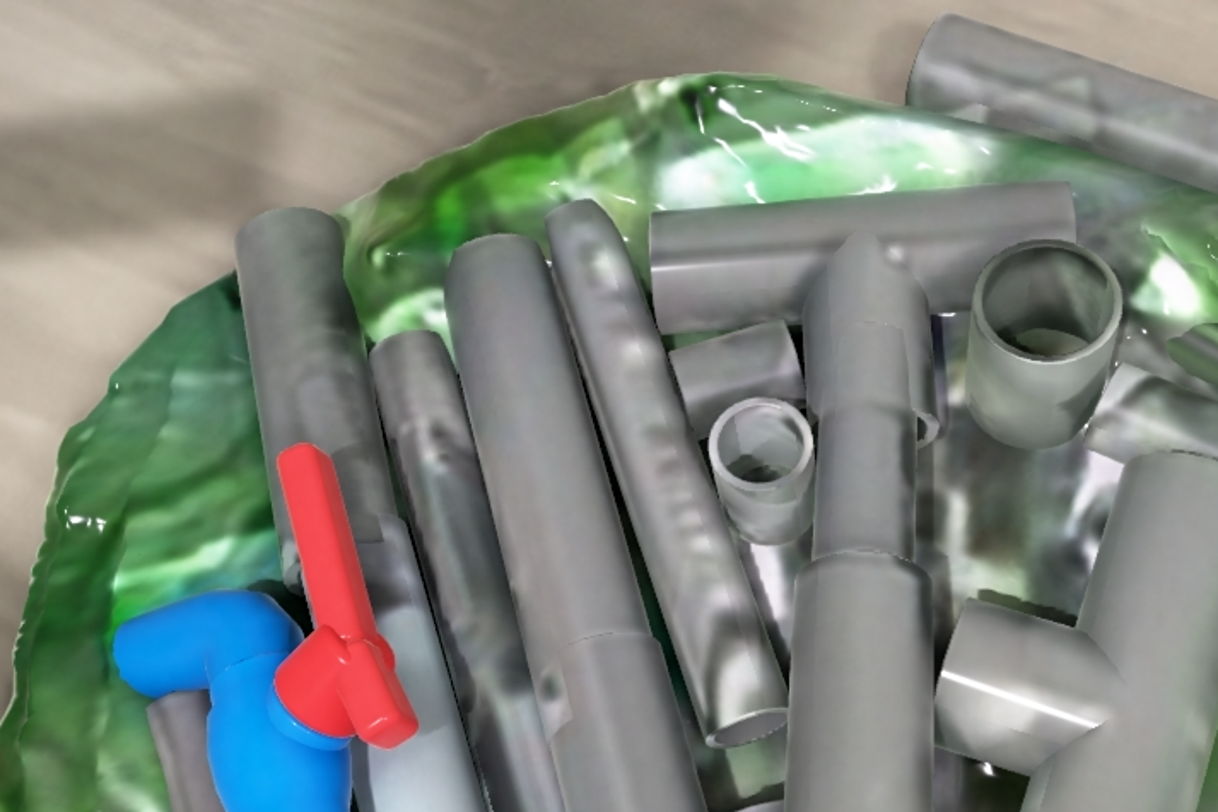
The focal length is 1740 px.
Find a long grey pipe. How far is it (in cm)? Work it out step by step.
Pixel: (504, 329)
Endpoints: (522, 637), (643, 603)
Span in the image = √((643 − 522)² + (637 − 603)²) = 126 px
Actual span ≈ 2.4 cm
Distance from the camera = focal length × actual span / span in the image = 1740 × 2.4 / 126 = 33.1 cm
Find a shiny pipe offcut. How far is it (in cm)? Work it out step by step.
Pixel: (624, 392)
Endpoints: (573, 200), (755, 741)
Span in the image = √((755 − 573)² + (741 − 200)²) = 571 px
Actual span ≈ 12.4 cm
Distance from the camera = focal length × actual span / span in the image = 1740 × 12.4 / 571 = 37.8 cm
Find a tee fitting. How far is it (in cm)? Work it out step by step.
Pixel: (1133, 686)
Endpoints: (937, 678), (1212, 750)
Span in the image = √((1212 − 937)² + (750 − 678)²) = 284 px
Actual span ≈ 5.0 cm
Distance from the camera = focal length × actual span / span in the image = 1740 × 5.0 / 284 = 30.6 cm
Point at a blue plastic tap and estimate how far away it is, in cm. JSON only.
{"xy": [270, 691], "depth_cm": 31.9}
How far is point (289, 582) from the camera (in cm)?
35.5
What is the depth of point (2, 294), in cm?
42.0
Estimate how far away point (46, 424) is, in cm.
40.3
